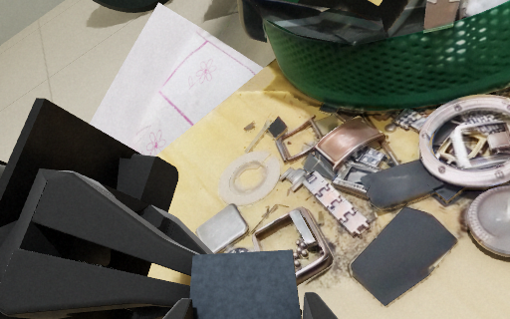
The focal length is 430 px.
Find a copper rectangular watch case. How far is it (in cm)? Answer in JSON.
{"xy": [344, 147], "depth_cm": 28.3}
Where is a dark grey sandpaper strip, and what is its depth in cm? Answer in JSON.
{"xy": [403, 180], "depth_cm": 25.5}
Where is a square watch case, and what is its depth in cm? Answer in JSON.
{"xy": [309, 271], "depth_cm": 23.8}
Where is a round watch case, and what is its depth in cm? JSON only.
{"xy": [440, 116], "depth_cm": 26.9}
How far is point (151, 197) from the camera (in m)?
0.19
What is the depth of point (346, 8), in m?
0.34
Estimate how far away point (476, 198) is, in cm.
22.4
